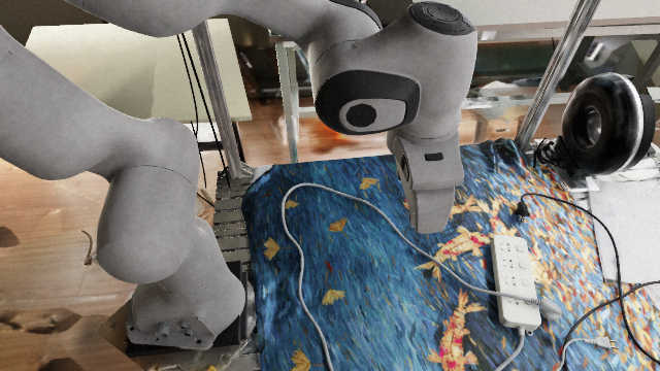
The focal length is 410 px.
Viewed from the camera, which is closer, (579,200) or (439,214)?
(439,214)

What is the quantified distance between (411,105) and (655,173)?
103.3 cm

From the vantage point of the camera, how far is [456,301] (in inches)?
33.93

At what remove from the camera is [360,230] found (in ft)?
3.23

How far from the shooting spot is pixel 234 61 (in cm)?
165.3

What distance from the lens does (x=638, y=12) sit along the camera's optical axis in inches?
66.99

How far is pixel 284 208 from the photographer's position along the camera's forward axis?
100.3 cm

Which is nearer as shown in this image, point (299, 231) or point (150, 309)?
point (150, 309)

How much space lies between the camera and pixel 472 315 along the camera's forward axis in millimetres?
840

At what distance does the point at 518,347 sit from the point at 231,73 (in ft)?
4.34

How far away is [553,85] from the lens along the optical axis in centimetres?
99.0

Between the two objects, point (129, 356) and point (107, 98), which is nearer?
point (129, 356)

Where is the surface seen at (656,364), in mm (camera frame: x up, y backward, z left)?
(-337, -775, -615)

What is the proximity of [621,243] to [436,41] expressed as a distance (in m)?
0.84

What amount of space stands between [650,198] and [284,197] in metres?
0.92

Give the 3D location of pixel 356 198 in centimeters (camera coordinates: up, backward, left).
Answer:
(-3.3, -103.8, -6.6)

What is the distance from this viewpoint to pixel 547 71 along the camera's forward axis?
3.205ft
